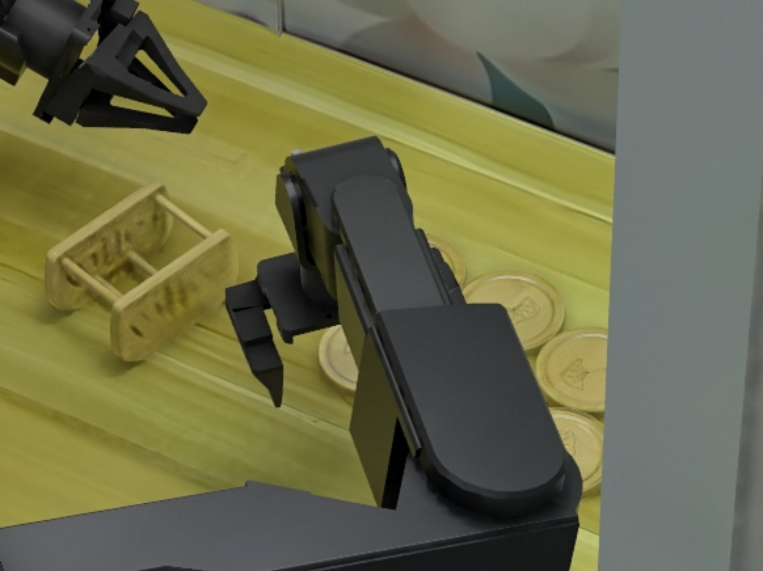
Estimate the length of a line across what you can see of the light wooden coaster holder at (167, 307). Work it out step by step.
Actual size ≈ 9.9 cm
Edge pixels: (102, 214), (184, 331)
Size in the image = √((184 − 102)² + (331 − 214)²) = 143 px
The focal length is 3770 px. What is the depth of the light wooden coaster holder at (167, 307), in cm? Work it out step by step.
Distance = focal length × actual size ÷ size in the image = 3770 × 9.9 ÷ 143 = 261.0 cm
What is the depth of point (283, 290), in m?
2.41
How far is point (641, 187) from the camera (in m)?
1.65
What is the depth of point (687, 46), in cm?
163.6
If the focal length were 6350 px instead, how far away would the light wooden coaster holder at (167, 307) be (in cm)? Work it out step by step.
Distance = focal length × actual size ÷ size in the image = 6350 × 9.9 ÷ 143 = 439.6 cm
